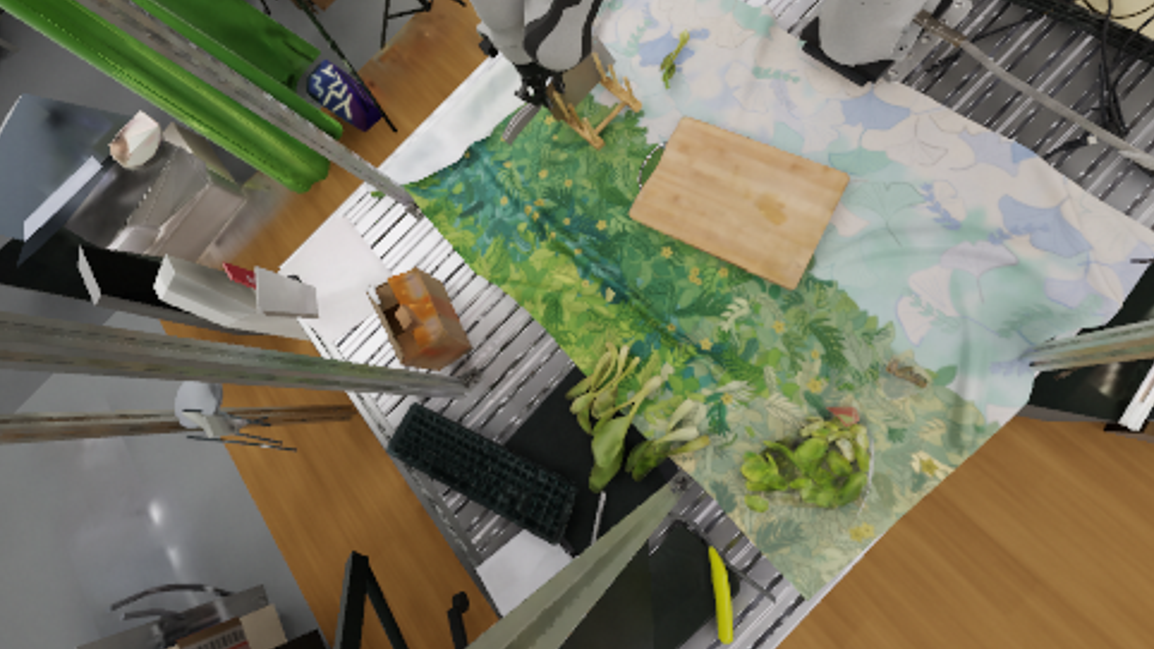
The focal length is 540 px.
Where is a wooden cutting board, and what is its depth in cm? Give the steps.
Pixel: (755, 197)
Endpoints: (709, 253), (759, 141)
Size in the image = √((759 - 709)² + (253 - 141)²) = 123 px
Actual size ≈ 24.1 cm
Depth = focal length · actual size / size in the image = 540 · 24.1 / 123 = 105.8 cm
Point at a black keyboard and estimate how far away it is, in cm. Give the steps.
Pixel: (463, 472)
Endpoints: (470, 500), (500, 445)
Size in the image = √((500 - 470)² + (500 - 445)²) = 63 px
Actual size ≈ 11.0 cm
Depth = focal length · actual size / size in the image = 540 · 11.0 / 63 = 94.3 cm
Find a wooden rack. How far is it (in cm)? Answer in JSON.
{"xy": [614, 85], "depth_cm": 114.5}
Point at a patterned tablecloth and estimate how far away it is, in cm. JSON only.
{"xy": [934, 216], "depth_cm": 92.5}
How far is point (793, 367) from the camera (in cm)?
91.7
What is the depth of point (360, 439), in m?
1.90
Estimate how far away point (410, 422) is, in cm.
104.3
